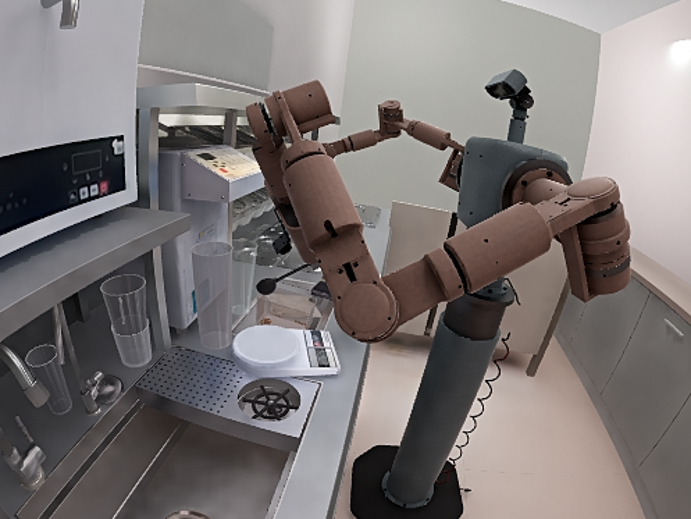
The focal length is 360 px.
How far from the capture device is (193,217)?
714mm

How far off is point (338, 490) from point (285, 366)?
0.284m

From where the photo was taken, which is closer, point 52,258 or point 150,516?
point 52,258

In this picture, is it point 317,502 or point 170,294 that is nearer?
point 317,502

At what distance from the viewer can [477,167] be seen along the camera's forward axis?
73.8 centimetres

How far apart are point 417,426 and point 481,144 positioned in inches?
32.08

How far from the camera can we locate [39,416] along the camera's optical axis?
429 mm

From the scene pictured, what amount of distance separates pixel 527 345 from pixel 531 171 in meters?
1.717

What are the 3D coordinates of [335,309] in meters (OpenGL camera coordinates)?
(-0.010, -0.053, -0.372)

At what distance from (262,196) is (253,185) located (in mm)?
513

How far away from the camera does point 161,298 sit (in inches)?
25.79

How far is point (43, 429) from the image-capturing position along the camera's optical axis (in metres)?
0.409

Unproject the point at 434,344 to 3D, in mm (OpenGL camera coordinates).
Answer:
(244, -229, -935)

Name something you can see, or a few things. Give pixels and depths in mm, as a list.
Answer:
- tall clear cylinder (212,269): 651 mm
- white kitchen scale (306,356): 714 mm
- chrome tap (25,461): 308 mm
- steel sink (106,479): 451 mm
- gooseneck tap (56,312): 342 mm

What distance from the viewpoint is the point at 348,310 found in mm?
367

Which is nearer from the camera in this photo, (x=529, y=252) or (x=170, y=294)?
(x=529, y=252)

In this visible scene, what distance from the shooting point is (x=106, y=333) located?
0.702 metres

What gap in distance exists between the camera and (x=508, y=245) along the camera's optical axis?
38.3 cm
